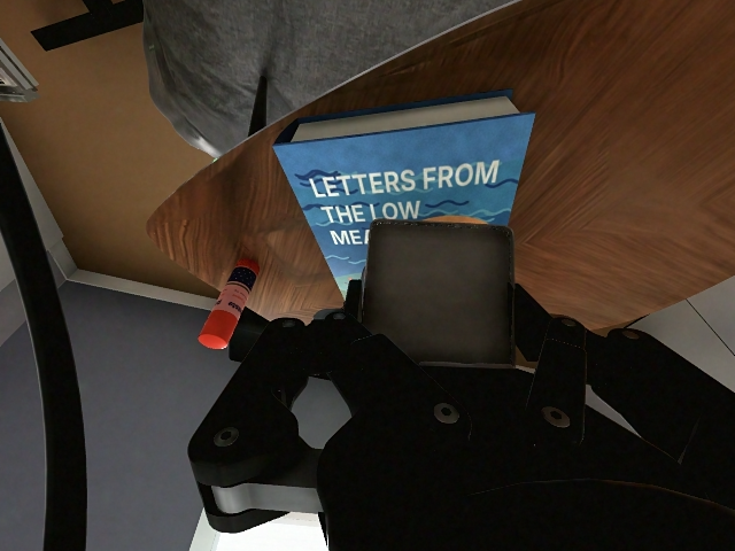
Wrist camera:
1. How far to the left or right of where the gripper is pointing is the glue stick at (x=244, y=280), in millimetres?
left 180 mm
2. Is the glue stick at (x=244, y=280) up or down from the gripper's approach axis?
down
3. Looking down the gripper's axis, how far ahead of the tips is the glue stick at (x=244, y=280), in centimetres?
14.5 cm
